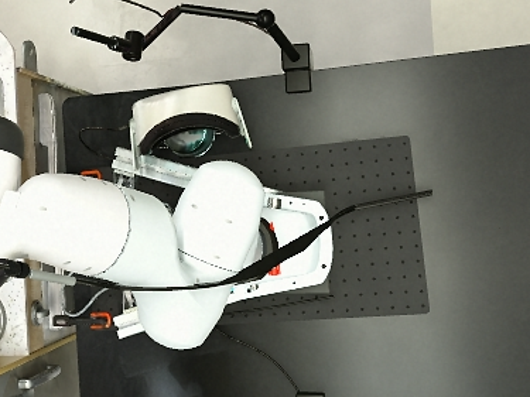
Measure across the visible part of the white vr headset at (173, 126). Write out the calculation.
Actual size ~ 19.4 cm
Endpoints: (130, 135), (241, 113)
Apparent size = sqrt((241 - 130)**2 + (135 - 113)**2) = 113 px
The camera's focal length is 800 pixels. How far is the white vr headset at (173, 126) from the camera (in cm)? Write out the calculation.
Depth = focal length * actual size / apparent size = 800 * 19.4 / 113 = 137.3 cm
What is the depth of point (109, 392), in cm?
149.5
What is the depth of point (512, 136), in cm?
135.5
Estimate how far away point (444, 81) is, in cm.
138.9
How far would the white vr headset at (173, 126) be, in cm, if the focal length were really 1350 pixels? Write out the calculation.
Depth = focal length * actual size / apparent size = 1350 * 19.4 / 113 = 231.8 cm
